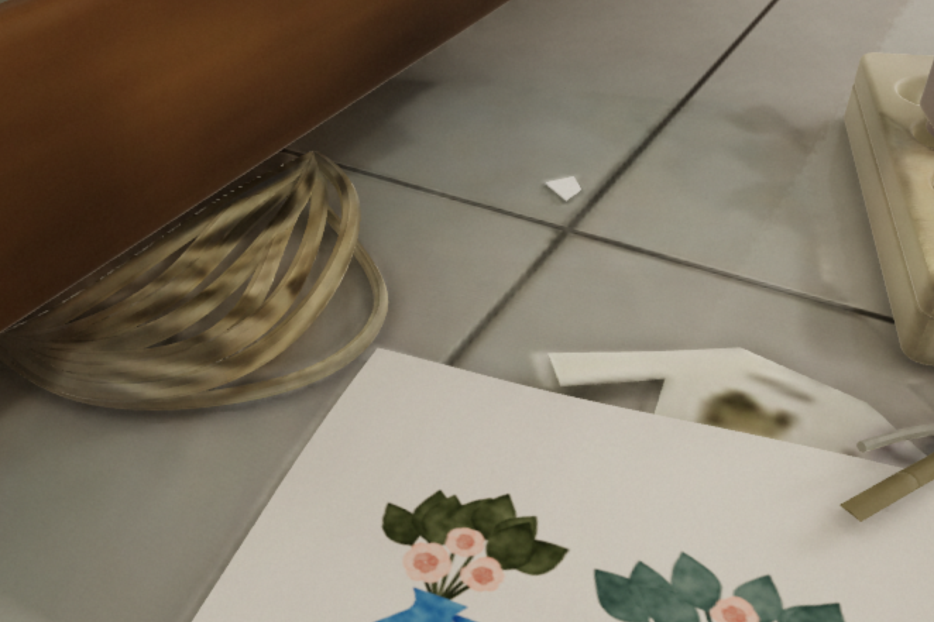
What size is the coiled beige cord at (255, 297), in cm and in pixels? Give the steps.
Actual size ≈ 12.4 cm
Opposite edges: (82, 402), (358, 236)
Apparent size = √((358 - 82)² + (402 - 236)²) = 322 px
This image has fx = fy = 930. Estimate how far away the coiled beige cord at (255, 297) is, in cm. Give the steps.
Distance from the camera = focal length · actual size / apparent size = 930 · 12.4 / 322 = 35.8 cm
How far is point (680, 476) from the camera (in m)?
0.302
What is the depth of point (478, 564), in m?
0.279
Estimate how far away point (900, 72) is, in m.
0.464
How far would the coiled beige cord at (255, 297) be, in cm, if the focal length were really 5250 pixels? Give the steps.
Distance from the camera = focal length · actual size / apparent size = 5250 · 12.4 / 322 = 202.2 cm
